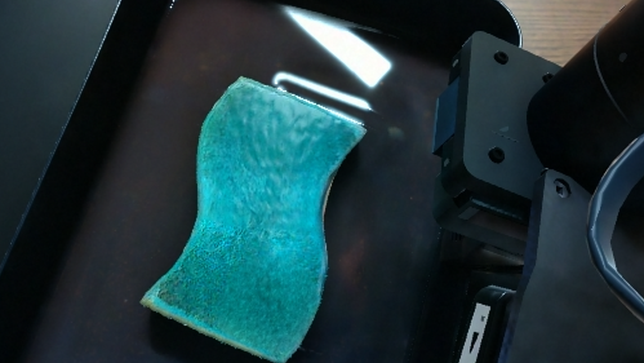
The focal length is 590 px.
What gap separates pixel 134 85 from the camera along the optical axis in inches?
11.81

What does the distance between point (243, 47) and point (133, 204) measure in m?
0.098

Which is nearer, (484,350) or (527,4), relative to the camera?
(484,350)

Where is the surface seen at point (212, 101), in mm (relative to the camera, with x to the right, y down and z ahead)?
(-56, -41, 303)

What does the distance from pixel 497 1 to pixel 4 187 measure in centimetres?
25.6

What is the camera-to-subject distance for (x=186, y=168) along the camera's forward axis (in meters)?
0.293

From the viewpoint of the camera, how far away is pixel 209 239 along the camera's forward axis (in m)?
0.259

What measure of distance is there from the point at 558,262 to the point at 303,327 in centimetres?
12.7

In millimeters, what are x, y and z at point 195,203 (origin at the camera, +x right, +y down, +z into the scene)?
(-61, 11, 290)

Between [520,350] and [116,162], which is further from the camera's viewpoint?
[116,162]

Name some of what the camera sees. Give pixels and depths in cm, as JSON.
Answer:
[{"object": "sponge", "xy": [248, 221], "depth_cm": 26.3}]

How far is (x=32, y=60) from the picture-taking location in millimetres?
306

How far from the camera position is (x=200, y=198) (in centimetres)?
26.4

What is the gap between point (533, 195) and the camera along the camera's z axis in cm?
17.6

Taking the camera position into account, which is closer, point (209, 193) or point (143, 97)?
point (209, 193)

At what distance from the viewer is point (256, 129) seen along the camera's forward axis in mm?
273

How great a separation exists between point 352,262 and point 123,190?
11.6 cm

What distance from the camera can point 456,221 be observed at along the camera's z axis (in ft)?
0.621
